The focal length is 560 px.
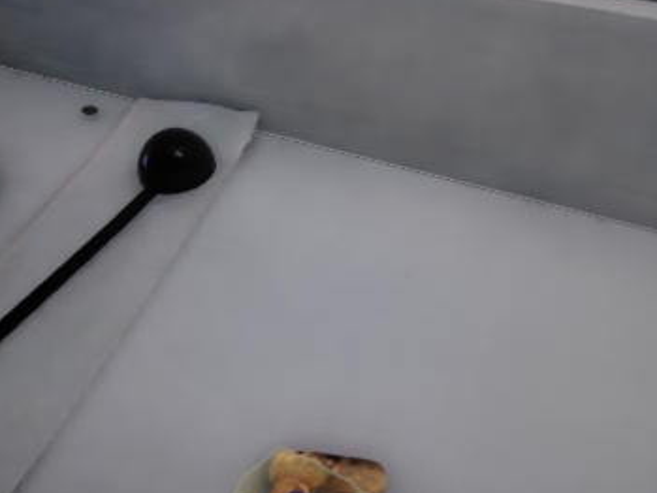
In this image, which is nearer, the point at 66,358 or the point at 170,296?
the point at 66,358

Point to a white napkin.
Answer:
(17, 399)

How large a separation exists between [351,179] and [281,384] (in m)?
0.133

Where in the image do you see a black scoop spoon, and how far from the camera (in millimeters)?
(164, 162), 290 millimeters

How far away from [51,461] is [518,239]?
0.229 meters

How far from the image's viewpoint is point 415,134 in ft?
1.008

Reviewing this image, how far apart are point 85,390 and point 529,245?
0.704ft

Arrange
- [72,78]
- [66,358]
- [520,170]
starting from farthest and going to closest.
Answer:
[72,78]
[520,170]
[66,358]

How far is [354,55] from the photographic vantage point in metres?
0.288

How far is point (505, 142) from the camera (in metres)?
0.291

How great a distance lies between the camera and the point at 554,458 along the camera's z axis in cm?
20.9

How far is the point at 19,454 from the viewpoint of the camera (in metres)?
0.200

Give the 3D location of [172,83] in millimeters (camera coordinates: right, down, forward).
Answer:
(-96, -100, 344)

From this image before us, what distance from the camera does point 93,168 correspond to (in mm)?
311

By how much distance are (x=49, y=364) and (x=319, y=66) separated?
0.637 feet

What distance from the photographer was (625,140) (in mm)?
268

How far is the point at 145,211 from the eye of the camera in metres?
0.289

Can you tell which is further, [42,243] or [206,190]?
[206,190]

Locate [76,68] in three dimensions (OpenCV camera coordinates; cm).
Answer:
(-16.5, -11.6, 36.5)
